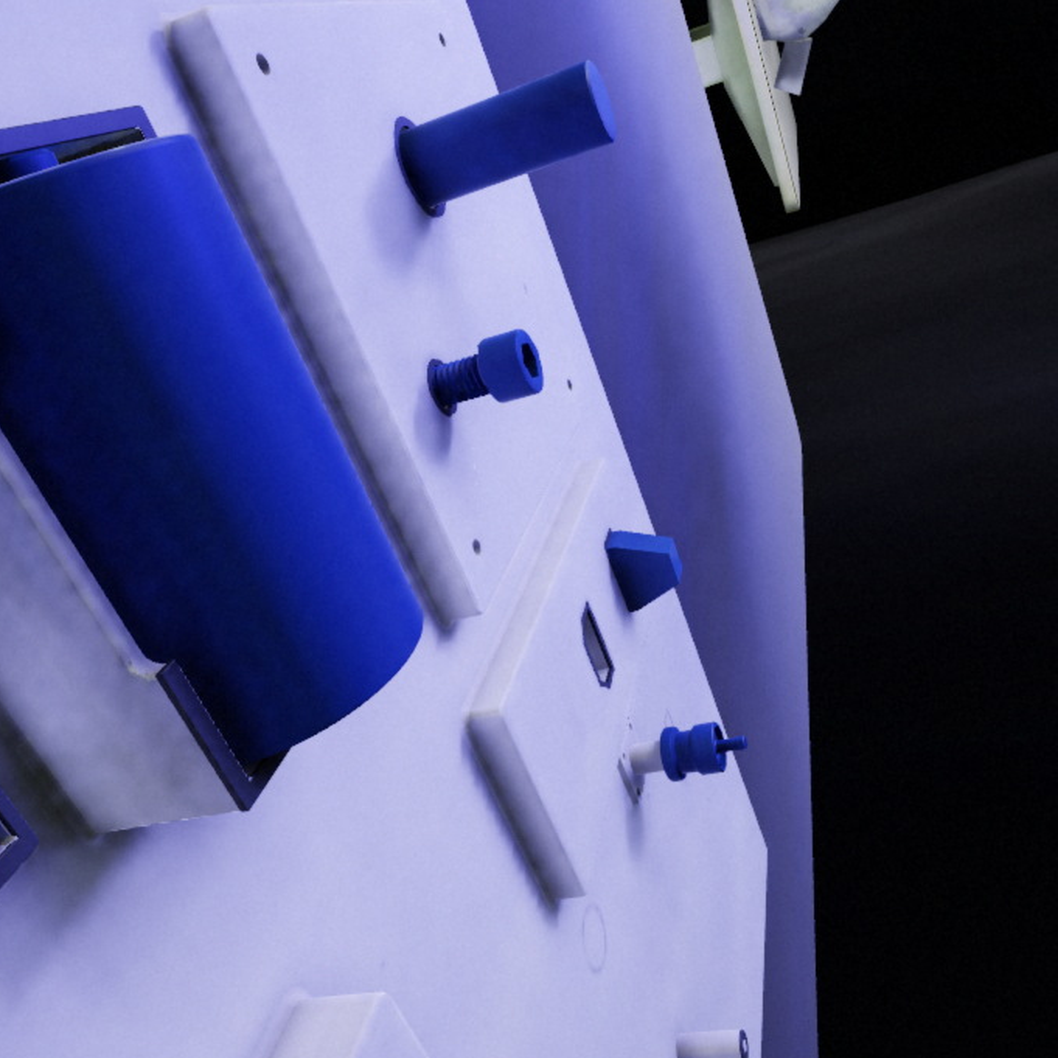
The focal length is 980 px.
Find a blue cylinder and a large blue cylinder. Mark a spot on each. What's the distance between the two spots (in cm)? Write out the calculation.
Blue cylinder: at (555, 111), depth ≈ 18.8 cm
Large blue cylinder: at (198, 471), depth ≈ 9.0 cm
Gap in the image plane ≈ 7.8 cm
Depth gap = 18.8 - 9.0 = 9.8 cm
Total distance = √(gap in the image plane² + depth gap²) = √(7.8² + 9.8²) = 12.5 cm
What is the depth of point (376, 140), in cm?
18.8
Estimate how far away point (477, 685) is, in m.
0.195
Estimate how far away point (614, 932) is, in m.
0.236
